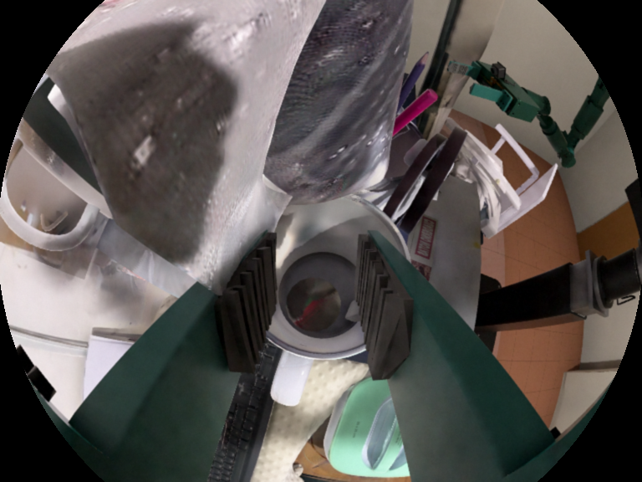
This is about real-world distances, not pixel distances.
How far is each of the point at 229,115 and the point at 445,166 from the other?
0.118 m

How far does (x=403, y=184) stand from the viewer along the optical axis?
0.373 ft

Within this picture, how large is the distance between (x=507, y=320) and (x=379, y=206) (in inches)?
29.21

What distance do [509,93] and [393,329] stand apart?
0.492 meters

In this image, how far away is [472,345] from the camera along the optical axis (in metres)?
0.024

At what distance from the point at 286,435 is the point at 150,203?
441 millimetres

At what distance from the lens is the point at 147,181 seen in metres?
0.016

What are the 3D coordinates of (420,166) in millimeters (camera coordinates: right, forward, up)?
(54, 109, 40)

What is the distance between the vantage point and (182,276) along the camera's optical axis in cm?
20.1

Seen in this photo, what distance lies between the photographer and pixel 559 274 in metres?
0.349

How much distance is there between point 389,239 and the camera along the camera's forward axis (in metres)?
0.114

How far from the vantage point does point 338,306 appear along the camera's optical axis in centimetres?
8.5

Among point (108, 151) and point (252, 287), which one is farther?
point (252, 287)

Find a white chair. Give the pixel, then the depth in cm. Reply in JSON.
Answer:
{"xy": [506, 192], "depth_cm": 76.7}

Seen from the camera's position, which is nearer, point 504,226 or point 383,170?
point 383,170

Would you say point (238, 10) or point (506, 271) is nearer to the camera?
point (238, 10)

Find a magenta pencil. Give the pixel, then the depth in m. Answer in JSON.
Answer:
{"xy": [415, 108], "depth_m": 0.095}

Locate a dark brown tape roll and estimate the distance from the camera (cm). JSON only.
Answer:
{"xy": [455, 143], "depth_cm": 10.4}

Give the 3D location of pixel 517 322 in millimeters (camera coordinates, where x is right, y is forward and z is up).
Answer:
(622, 476, -258)

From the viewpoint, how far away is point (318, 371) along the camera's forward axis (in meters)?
0.337
